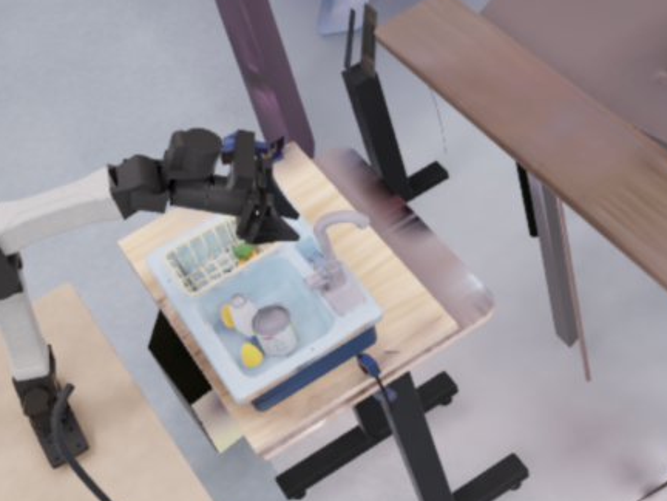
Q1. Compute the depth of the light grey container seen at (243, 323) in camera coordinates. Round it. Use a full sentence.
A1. The light grey container seen at (243, 323) appears at a camera distance of 1.9 metres.

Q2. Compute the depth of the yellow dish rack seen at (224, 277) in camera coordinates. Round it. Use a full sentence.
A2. The distance from the camera to the yellow dish rack seen at (224, 277) is 2.0 metres.

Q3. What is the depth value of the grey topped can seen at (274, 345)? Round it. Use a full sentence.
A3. The photo places the grey topped can seen at (274, 345) at a depth of 1.9 metres.

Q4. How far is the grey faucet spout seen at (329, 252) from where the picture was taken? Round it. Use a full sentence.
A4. Judging by eye, the grey faucet spout seen at (329, 252) is 1.8 metres from the camera.

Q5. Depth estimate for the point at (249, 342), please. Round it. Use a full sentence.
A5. The estimated depth of the point at (249, 342) from the camera is 2.0 metres.

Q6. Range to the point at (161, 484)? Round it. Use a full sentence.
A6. The photo places the point at (161, 484) at a depth of 1.9 metres.

